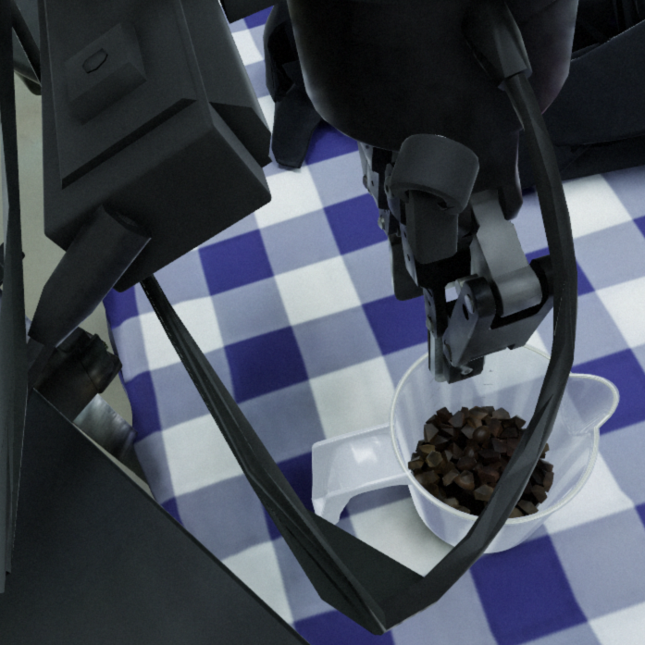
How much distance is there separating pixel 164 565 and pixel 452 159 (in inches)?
7.09

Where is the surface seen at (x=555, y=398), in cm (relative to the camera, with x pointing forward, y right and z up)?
(16.9, 5.3, -1.7)

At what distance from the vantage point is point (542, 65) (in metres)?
0.185

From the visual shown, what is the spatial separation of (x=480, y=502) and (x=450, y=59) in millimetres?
233

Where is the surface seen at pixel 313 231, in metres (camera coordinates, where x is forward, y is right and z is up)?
(0.481, -0.006, 0.059)

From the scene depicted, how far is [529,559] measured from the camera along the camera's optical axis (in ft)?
1.176

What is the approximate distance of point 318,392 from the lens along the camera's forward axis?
41.9 cm

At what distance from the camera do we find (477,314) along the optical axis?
0.668 ft

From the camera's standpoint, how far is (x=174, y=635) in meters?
0.224

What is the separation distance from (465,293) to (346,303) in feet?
0.790

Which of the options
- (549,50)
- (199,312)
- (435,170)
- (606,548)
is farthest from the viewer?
(199,312)

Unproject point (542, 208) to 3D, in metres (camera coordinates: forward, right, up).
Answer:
(0.165, 0.049, 0.025)

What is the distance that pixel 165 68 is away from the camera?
0.135m

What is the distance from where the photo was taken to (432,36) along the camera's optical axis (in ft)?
0.556

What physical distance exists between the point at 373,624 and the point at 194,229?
81 millimetres

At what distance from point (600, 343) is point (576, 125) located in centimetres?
12.9

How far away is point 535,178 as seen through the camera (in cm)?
16.4

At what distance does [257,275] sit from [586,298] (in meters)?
0.197

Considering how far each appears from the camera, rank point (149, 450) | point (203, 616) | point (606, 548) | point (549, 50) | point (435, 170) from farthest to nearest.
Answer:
point (149, 450) → point (606, 548) → point (203, 616) → point (549, 50) → point (435, 170)

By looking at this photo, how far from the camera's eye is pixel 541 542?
362 millimetres

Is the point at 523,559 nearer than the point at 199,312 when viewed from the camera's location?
Yes

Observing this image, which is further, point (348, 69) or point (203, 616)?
point (203, 616)

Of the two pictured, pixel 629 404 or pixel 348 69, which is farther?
pixel 629 404
